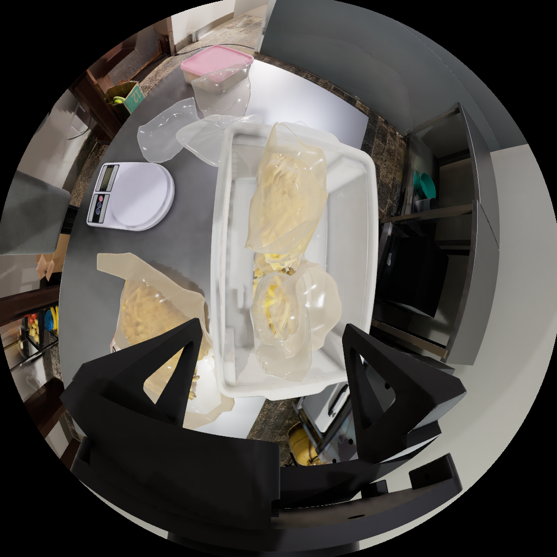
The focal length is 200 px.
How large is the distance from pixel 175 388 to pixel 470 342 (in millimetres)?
1384

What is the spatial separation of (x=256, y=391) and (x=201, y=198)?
390 mm

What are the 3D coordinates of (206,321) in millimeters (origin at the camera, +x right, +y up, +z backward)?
(-158, -95, -405)

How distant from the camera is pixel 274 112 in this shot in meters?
0.39

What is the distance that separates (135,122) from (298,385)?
0.72 meters

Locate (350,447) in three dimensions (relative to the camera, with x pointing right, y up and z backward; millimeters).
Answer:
(386, -912, -727)

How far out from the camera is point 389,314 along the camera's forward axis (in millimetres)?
1417

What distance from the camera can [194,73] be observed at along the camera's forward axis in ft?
0.85

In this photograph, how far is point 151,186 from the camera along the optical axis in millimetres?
308

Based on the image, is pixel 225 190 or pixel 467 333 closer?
pixel 225 190

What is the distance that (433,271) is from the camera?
109.2 centimetres

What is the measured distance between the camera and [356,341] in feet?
0.31

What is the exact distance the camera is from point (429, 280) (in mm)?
1086

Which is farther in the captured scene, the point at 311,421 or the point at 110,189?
the point at 311,421

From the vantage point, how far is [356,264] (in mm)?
354

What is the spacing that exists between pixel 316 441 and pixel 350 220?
138.1 cm

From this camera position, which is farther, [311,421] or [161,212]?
[311,421]
